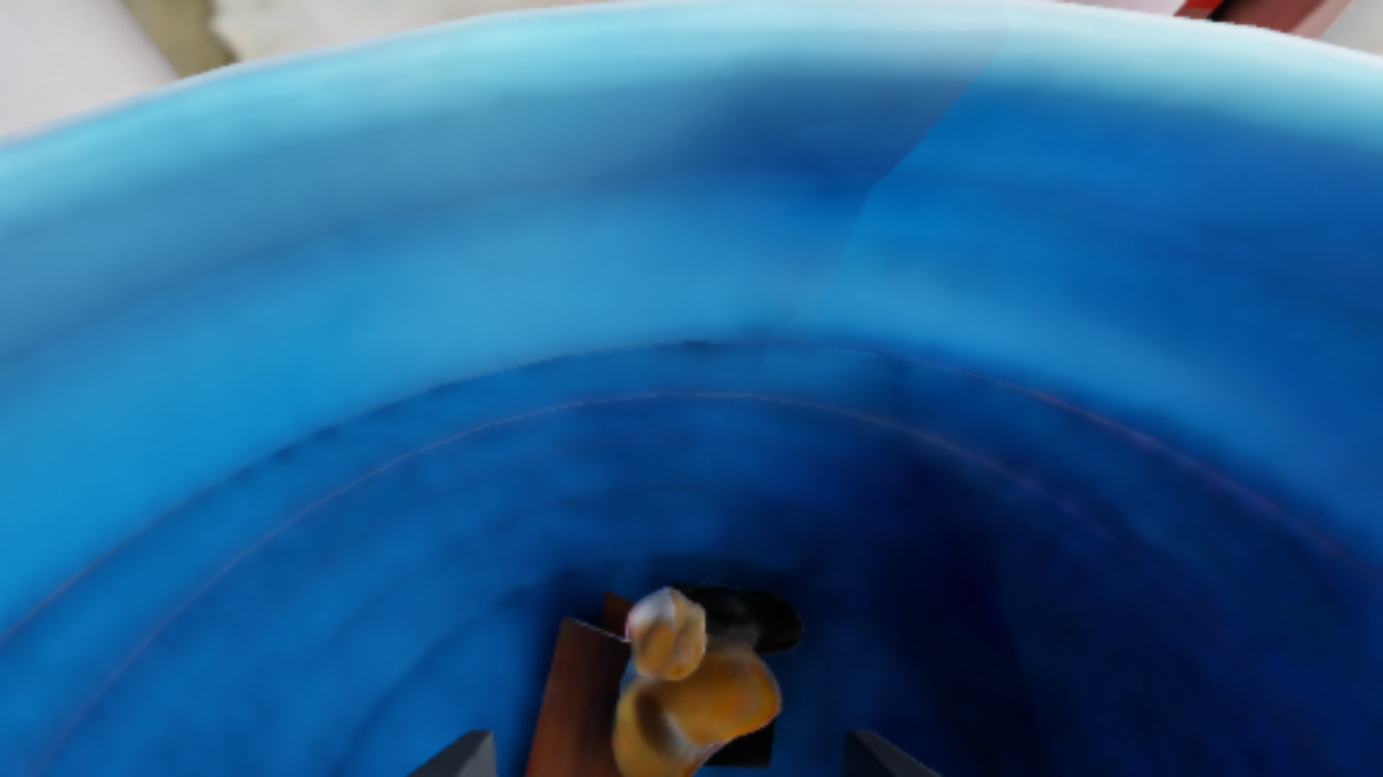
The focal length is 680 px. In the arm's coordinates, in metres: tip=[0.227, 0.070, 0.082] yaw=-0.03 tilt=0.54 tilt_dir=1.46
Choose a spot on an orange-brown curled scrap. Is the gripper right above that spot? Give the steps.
Orange-brown curled scrap: pixel (717, 681)
Spot straight below the gripper: (654, 729)
Error right in the picture ≈ 0.012 m
Error up in the picture ≈ 0.008 m
Picture right, in the arm's axes = (cos(yaw), sin(yaw)) = (cos(-0.03), sin(-0.03)) = (1.000, -0.030)
Picture up, in the arm's axes = (-sin(yaw), cos(yaw)) = (0.030, 1.000)
Move = error right × picture right + error up × picture up = 0.012 × (1.000, -0.030) + 0.008 × (0.030, 1.000) = (0.012, 0.008) m
New position = tip + move = (0.227, 0.070) + (0.012, 0.008) = (0.239, 0.078) m
Length of the move = √(0.012² + 0.008²) = 0.014 m
Lined up (within 0.02 m)? 0.014 < 0.02, so yes
